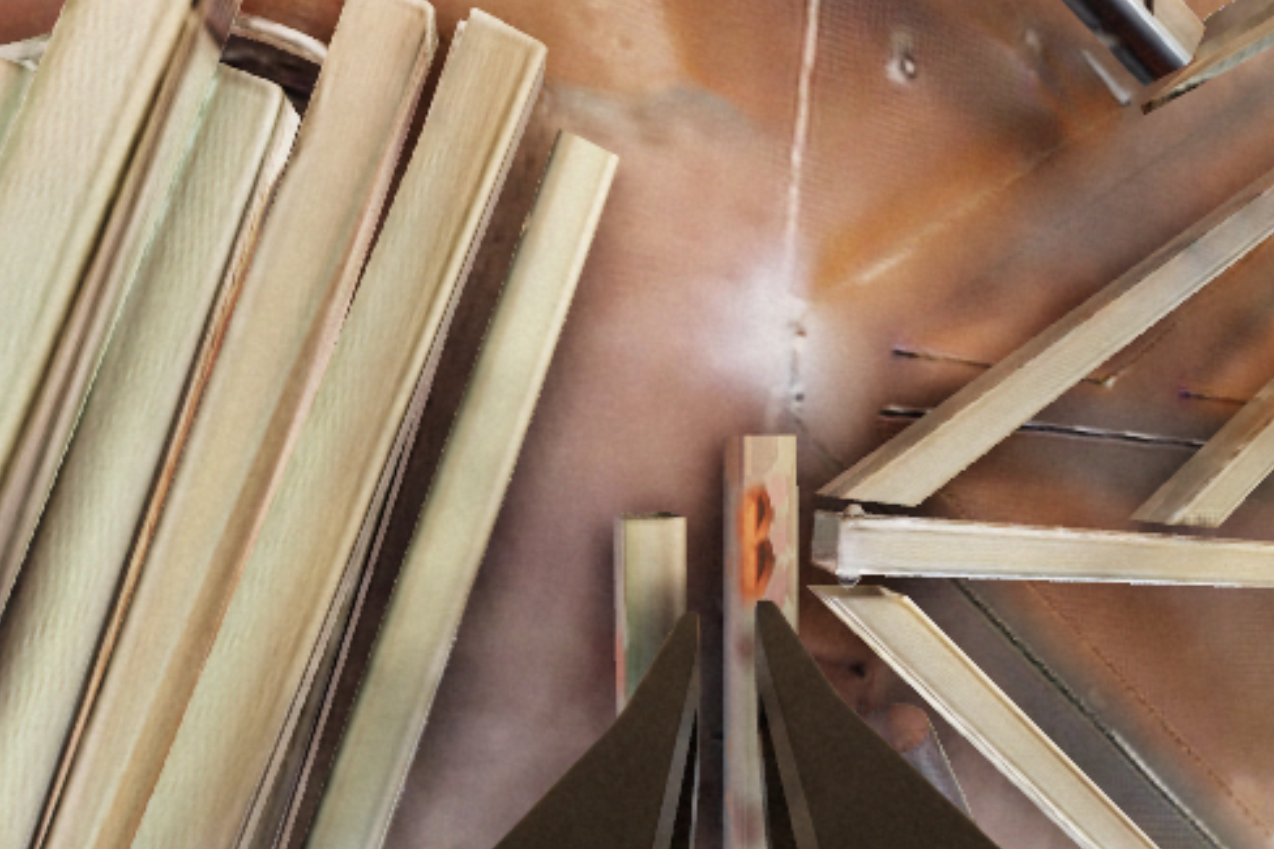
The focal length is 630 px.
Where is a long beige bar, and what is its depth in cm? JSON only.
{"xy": [473, 455], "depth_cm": 10.7}
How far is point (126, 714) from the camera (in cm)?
9.1
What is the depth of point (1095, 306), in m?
0.160
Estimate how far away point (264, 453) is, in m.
0.097
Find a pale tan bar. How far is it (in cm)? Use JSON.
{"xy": [254, 693], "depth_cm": 8.6}
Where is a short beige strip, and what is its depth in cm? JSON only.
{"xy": [1233, 442], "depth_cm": 17.8}
